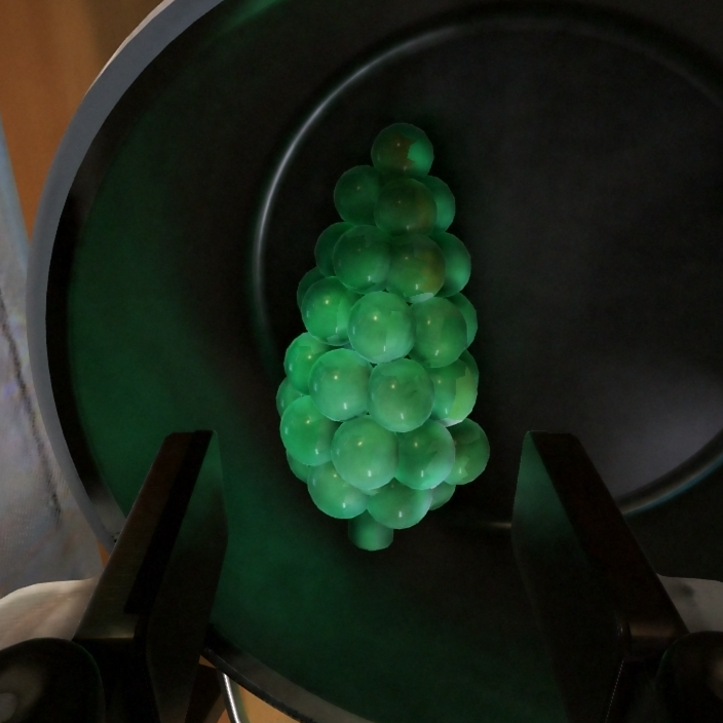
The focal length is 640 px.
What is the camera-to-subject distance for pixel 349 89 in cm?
12.5

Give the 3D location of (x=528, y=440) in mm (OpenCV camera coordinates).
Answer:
(24, 11, 91)

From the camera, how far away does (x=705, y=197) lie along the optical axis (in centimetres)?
11.6

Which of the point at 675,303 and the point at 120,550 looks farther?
the point at 675,303

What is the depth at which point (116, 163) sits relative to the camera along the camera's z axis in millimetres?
82

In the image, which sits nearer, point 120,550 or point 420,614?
point 120,550

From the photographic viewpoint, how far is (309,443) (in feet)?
0.39

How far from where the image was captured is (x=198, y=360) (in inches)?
5.22

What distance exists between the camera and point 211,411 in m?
0.14

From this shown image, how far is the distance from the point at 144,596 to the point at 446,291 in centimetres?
7.6

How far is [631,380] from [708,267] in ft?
0.09

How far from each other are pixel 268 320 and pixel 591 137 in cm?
8.0

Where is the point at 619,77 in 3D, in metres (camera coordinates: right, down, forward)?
(0.045, -0.049, 0.112)

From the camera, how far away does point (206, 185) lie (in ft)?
0.37

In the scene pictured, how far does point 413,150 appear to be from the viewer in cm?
11.2
